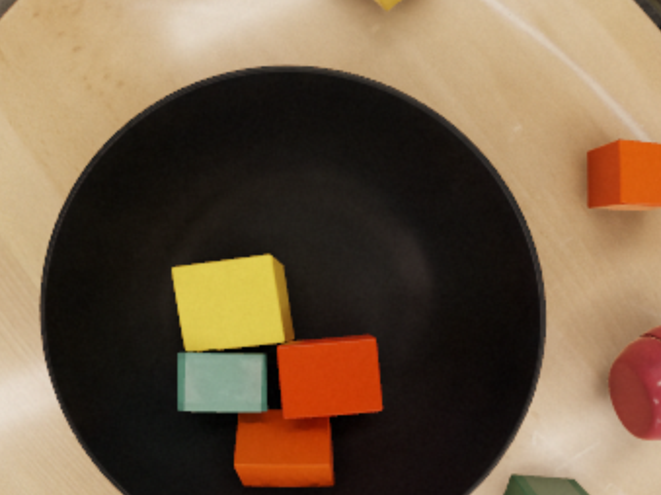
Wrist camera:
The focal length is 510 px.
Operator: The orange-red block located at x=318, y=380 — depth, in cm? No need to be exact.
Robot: approx. 17 cm
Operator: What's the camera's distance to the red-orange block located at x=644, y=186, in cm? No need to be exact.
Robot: approx. 18 cm
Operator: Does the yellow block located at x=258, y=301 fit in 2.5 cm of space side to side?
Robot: no
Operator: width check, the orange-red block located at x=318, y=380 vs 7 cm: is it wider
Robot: no
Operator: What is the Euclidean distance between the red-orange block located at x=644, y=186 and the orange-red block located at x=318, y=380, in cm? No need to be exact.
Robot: approx. 15 cm
